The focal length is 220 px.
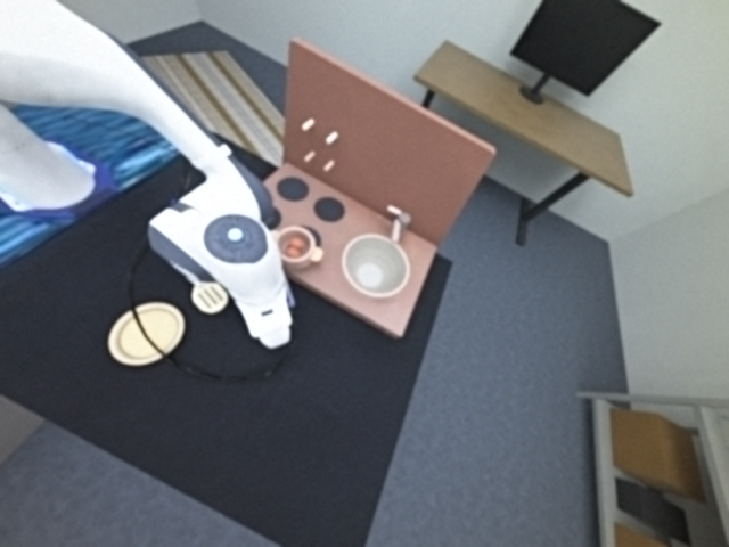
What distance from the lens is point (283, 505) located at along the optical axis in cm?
43.3

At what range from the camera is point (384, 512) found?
1.03 m

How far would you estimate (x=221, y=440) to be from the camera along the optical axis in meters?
0.45

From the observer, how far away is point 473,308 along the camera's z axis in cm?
160.7

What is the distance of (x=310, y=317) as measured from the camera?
1.944 ft

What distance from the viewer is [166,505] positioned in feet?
2.91

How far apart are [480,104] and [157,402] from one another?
1943 millimetres

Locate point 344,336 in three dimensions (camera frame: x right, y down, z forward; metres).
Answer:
(-0.053, 0.168, 0.592)

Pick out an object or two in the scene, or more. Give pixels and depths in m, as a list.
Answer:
- pink pot (291, 233): 0.576 m

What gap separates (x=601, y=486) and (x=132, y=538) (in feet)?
7.15

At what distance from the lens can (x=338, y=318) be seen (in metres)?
0.61

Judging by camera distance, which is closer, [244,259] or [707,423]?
[244,259]

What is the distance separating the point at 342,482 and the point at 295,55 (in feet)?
3.01

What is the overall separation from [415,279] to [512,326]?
136.8 centimetres

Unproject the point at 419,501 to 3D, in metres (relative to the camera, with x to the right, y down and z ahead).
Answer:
(0.267, 1.103, 1.075)

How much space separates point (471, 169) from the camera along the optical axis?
50.7 cm

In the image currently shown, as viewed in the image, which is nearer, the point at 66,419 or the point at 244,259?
the point at 244,259
